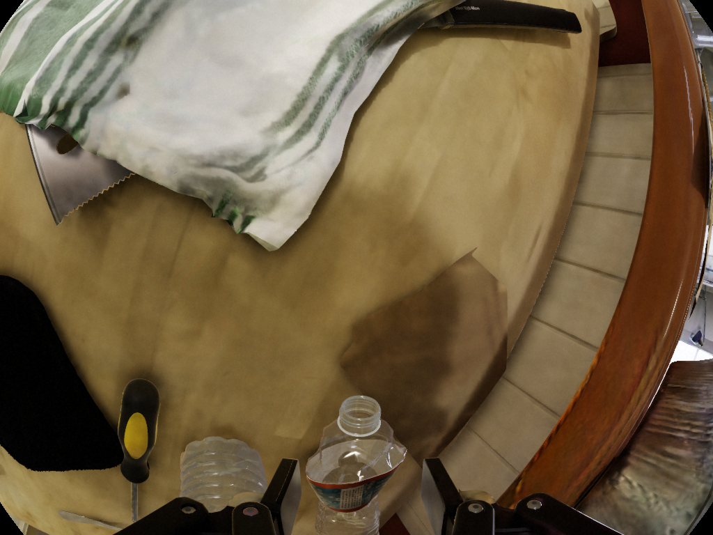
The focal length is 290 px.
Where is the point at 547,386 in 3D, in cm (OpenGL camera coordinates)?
(21.8, -13.6, -26.7)

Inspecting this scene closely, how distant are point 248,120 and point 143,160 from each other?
0.053 meters

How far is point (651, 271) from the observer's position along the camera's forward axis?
0.093m

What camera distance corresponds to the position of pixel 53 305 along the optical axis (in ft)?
0.355

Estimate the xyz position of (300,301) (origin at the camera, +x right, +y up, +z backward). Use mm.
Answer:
(-33, -20, -171)

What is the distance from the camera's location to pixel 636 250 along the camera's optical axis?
0.104 m

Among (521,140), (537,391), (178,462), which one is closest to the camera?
(178,462)

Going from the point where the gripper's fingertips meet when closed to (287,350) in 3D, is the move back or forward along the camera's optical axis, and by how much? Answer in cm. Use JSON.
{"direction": "forward", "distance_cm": 6.7}

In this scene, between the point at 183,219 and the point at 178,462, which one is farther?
the point at 178,462

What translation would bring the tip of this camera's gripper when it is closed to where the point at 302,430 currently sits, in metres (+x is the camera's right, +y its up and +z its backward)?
(-0.043, -0.031, -0.088)

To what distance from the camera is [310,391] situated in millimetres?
189

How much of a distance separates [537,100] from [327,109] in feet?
0.709

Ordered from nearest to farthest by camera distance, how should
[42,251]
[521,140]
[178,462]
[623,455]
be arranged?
1. [623,455]
2. [42,251]
3. [178,462]
4. [521,140]

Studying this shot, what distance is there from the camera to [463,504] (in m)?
0.066

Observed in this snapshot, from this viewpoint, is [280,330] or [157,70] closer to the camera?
[157,70]

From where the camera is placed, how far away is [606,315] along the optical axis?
0.235 m

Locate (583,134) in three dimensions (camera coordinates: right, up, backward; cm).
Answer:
(26.7, 15.6, -24.9)

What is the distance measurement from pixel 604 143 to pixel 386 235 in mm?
373

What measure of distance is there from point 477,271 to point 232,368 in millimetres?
189

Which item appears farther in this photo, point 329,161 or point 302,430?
point 302,430

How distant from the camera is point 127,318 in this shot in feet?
0.431

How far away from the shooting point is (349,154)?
0.523ft

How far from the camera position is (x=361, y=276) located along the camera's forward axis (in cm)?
18.2

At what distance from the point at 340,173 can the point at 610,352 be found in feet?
0.570

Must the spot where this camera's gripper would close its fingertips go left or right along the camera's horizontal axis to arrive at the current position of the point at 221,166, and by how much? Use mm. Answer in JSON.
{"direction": "left", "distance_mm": 65}

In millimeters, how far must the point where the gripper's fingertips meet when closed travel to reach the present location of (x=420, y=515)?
353

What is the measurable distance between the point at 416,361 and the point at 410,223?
4.16 inches
